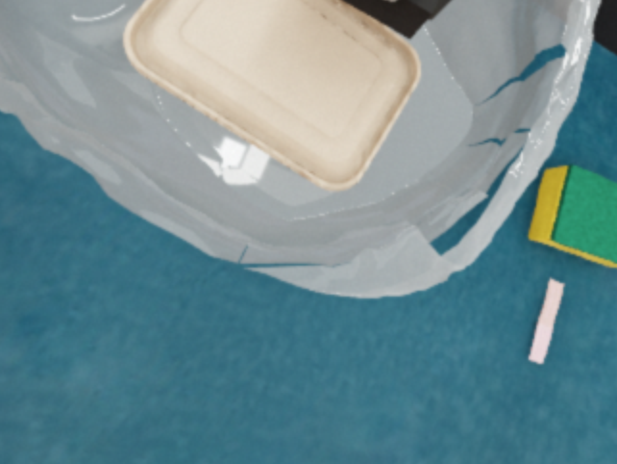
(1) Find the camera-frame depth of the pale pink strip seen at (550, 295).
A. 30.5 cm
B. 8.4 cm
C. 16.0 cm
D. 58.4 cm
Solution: A
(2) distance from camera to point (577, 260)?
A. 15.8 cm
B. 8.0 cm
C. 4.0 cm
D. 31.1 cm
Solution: D
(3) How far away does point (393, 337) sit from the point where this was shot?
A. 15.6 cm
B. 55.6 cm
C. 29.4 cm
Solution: C
